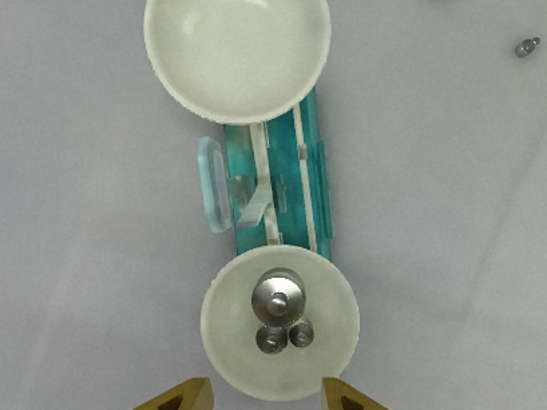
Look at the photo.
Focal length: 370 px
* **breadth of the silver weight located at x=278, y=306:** 2.2 cm.
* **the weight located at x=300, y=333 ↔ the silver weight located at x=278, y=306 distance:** 2.7 cm.
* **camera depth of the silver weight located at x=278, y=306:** 14.6 cm.
